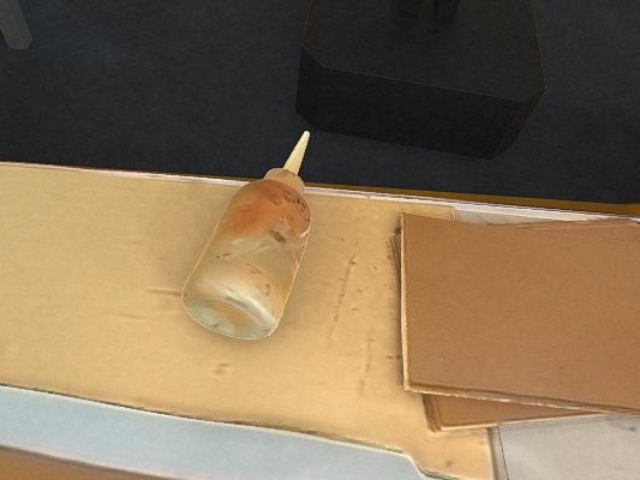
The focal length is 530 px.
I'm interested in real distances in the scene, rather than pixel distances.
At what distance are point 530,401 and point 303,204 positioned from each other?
0.628 ft

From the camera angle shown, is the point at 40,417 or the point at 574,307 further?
the point at 574,307

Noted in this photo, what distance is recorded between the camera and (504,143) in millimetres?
1411

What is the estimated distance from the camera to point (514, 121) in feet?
4.364

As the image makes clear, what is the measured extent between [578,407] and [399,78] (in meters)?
1.042

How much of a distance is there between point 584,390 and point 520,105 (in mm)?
1065

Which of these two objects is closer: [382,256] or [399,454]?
[399,454]

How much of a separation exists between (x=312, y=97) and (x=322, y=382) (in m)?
1.115

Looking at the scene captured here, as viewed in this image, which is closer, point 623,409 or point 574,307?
point 623,409

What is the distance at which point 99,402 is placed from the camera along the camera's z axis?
312 millimetres

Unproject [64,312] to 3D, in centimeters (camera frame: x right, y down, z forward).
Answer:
(-16.5, 4.7, 34.3)

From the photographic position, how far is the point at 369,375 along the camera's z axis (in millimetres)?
343

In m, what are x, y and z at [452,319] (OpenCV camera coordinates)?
(0.090, 0.055, 0.363)

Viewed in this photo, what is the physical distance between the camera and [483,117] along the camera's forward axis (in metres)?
1.319

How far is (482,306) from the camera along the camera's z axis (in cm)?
37.1

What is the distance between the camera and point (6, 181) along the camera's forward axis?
39.3 cm

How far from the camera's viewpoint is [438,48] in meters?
1.338
